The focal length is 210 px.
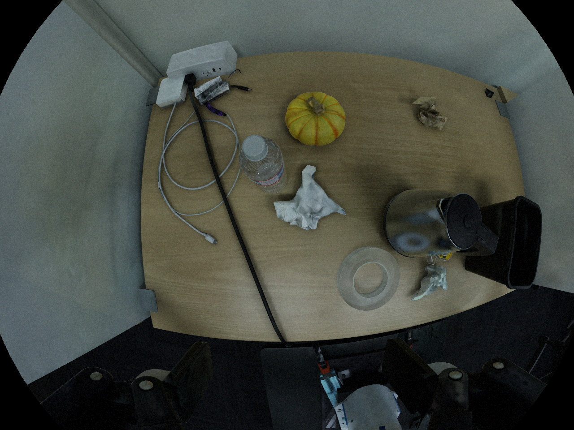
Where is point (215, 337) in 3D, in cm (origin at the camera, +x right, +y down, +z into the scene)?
(-16.4, 28.1, 41.8)

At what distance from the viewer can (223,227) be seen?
430 millimetres

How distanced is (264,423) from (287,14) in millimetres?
2334

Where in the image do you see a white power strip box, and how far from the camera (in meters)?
[216, 62], 0.399 meters

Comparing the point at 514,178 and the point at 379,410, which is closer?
the point at 379,410

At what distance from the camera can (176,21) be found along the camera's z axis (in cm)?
31.5

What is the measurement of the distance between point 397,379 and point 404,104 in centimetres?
55.2

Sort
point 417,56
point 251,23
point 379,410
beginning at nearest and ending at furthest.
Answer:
point 379,410, point 251,23, point 417,56

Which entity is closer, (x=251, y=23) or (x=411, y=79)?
(x=251, y=23)

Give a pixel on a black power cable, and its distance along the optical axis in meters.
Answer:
(190, 82), 0.422 meters

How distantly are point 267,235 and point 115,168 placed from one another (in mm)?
387

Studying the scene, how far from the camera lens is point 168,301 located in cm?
42.8

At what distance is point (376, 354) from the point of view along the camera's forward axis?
47.8cm

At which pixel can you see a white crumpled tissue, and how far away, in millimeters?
[312,197], 402 millimeters

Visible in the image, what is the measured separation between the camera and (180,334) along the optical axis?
1.226 meters

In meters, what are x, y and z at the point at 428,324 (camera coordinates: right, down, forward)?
(0.426, 0.330, 0.490)

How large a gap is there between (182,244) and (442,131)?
0.685 meters

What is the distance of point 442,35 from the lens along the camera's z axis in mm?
330

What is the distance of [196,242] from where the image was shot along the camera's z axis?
0.431 m

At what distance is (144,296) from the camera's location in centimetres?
42.8
